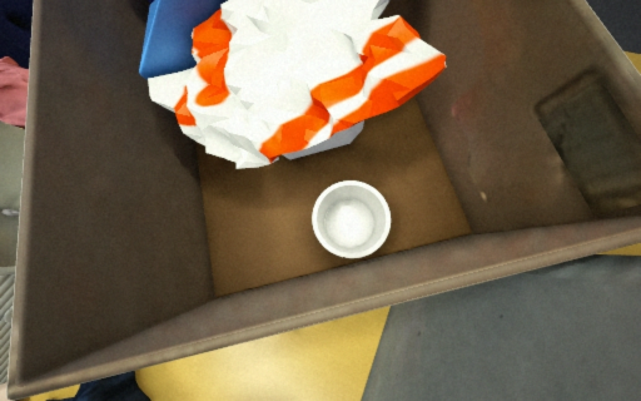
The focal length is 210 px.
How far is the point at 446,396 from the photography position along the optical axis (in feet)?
0.51

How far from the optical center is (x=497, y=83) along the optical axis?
0.621ft

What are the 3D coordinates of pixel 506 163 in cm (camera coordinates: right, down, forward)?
(17.6, -3.5, 20.2)

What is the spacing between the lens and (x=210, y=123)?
0.20 m

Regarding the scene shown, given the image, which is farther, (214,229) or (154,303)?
(214,229)

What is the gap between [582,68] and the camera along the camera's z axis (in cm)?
13.2

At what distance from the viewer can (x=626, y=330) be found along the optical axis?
0.263ft

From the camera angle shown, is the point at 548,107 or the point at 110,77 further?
the point at 110,77

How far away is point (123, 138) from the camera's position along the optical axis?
0.689ft

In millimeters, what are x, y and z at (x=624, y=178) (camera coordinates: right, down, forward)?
(179, -13, 126)

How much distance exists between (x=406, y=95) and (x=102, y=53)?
0.978 ft

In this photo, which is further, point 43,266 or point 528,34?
point 528,34

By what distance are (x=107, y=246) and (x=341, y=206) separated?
0.23 m

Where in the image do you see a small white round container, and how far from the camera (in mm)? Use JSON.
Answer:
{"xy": [347, 204], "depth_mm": 291}

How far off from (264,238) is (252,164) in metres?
0.11

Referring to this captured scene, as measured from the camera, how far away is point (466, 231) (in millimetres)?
273

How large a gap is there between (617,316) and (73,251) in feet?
0.96

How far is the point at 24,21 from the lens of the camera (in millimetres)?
1262
